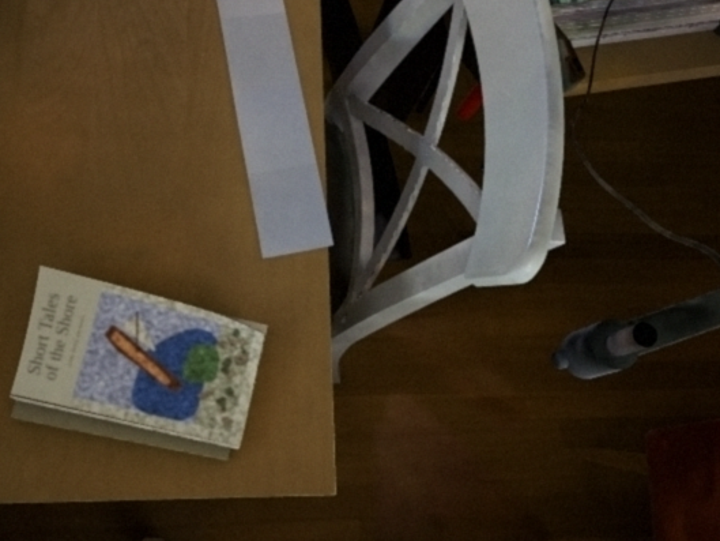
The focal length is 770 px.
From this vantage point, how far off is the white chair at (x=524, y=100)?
719 millimetres
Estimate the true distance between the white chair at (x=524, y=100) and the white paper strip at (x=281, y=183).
252 millimetres
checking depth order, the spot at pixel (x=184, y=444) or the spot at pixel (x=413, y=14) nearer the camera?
the spot at pixel (x=184, y=444)
